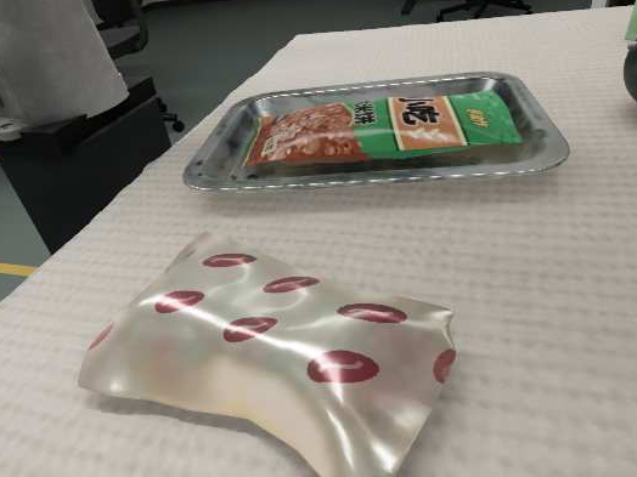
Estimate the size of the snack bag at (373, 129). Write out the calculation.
Actual size ~ 20.5 cm
Endpoints: (250, 138), (511, 119)
Size in pixels = sqrt((511 - 250)**2 + (138 - 119)**2) = 262 px
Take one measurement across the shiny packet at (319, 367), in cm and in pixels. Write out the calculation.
Actual size ~ 13.2 cm
Endpoints: (133, 299), (431, 409)
Size in pixels = sqrt((431 - 133)**2 + (409 - 299)**2) = 318 px
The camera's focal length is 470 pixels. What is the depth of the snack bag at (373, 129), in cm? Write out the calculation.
Depth = focal length * actual size / size in pixels = 470 * 20.5 / 262 = 36.8 cm
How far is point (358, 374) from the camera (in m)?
0.165
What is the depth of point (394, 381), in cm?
16.9
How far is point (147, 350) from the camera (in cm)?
20.2
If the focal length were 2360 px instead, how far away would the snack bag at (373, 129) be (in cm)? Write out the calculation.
Depth = focal length * actual size / size in pixels = 2360 * 20.5 / 262 = 184.7 cm
